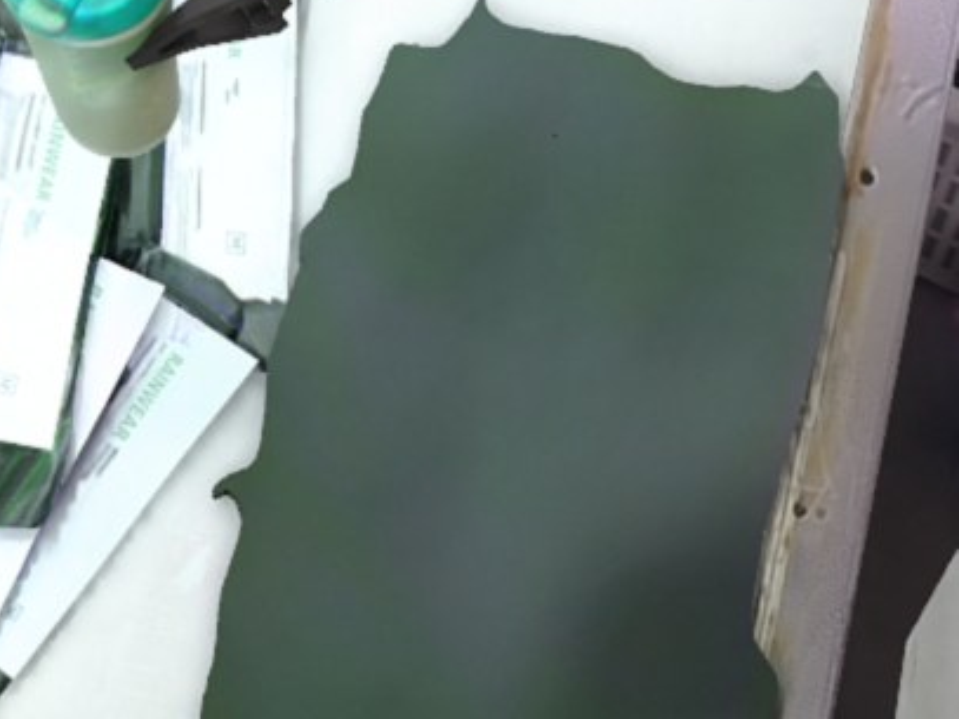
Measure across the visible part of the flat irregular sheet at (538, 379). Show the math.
Real size ≈ 27.6 cm
Edge pixels: (273, 345), (798, 413)
Size in pixels = √((798 − 273)² + (413 − 345)²) = 529 px
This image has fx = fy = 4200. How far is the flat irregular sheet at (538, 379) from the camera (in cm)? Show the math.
Depth = focal length × real size ÷ size in pixels = 4200 × 27.6 ÷ 529 = 219.1 cm
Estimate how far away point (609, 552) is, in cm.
215.3
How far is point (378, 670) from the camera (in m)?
2.126
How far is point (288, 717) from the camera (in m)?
2.116
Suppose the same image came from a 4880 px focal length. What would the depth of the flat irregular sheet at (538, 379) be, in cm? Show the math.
Depth = focal length × real size ÷ size in pixels = 4880 × 27.6 ÷ 529 = 254.6 cm
